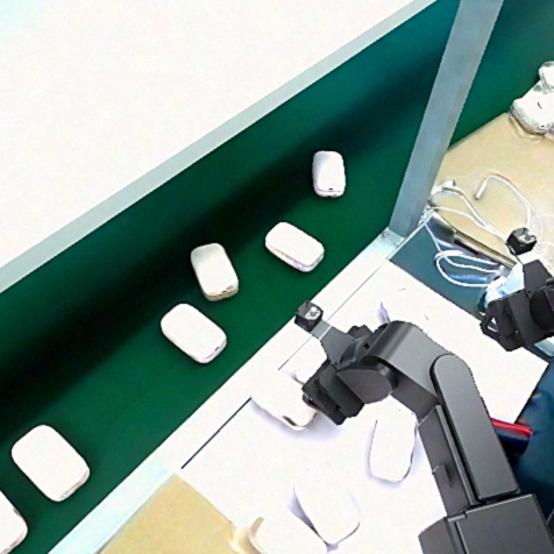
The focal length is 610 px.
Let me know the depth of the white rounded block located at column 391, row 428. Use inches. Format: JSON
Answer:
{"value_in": 31.7}
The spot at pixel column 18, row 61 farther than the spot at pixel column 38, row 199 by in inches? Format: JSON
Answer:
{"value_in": 3.2}
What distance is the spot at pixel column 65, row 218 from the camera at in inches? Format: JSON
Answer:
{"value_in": 16.0}
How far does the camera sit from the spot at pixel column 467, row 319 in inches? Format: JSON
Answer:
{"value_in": 38.0}
